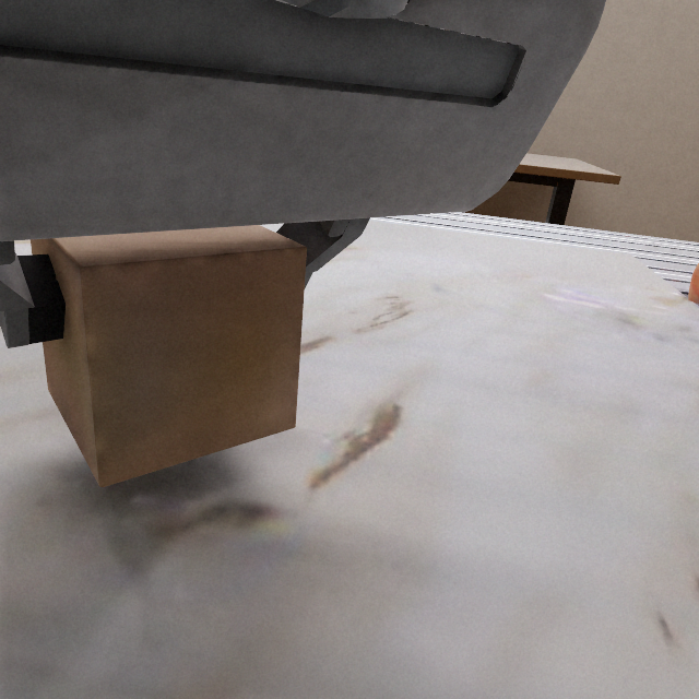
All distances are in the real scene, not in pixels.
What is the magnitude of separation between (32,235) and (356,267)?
1.092 ft

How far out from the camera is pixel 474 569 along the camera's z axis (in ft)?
0.515

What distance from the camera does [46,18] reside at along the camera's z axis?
0.268 ft

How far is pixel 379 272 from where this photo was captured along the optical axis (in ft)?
1.389

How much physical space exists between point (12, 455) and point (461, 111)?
0.174 metres

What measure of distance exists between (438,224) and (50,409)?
0.504 meters

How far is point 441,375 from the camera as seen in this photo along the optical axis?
0.886 ft

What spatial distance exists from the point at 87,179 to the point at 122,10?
0.030 m

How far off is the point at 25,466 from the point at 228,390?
0.255 ft

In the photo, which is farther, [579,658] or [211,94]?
[579,658]

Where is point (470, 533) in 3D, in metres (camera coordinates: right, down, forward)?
(0.037, 0.057, 0.170)

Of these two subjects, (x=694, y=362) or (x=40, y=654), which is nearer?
(x=40, y=654)

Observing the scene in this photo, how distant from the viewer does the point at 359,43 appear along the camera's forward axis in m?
0.112

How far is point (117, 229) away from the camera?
0.117 m

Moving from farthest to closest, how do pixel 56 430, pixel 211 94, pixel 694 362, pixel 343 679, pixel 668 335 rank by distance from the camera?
1. pixel 668 335
2. pixel 694 362
3. pixel 56 430
4. pixel 343 679
5. pixel 211 94

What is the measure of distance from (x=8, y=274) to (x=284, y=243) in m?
0.068

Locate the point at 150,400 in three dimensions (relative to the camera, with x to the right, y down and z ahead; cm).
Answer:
(-5.2, 1.3, 14.3)

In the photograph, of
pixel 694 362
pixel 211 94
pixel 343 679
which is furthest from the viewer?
pixel 694 362

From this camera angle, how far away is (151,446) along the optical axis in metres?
0.149

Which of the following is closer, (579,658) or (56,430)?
(579,658)

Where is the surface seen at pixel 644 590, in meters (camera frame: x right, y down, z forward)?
(0.083, 0.068, 0.156)

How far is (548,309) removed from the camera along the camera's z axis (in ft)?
1.248

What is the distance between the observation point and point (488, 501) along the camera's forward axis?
185mm
